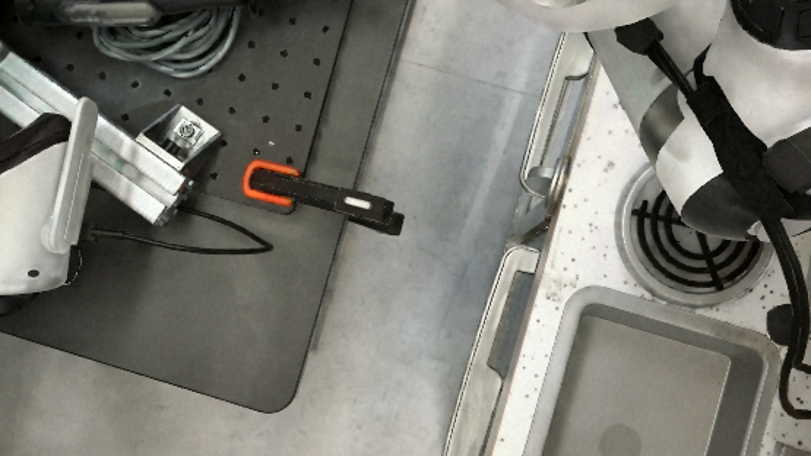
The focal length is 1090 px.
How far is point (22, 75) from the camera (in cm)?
76.4
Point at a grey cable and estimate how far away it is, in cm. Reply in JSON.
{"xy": [117, 46], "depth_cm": 78.3}
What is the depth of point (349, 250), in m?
1.503
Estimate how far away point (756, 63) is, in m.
0.449
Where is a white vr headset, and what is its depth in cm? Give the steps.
Pixel: (22, 187)
Edges: (10, 136), (10, 294)
Size in pixels = 294 - 136 = 158 px
Real size ≈ 9.6 cm
Distance from the camera = focal length × real size / size in pixels = 1090 × 9.6 / 158 = 66.2 cm
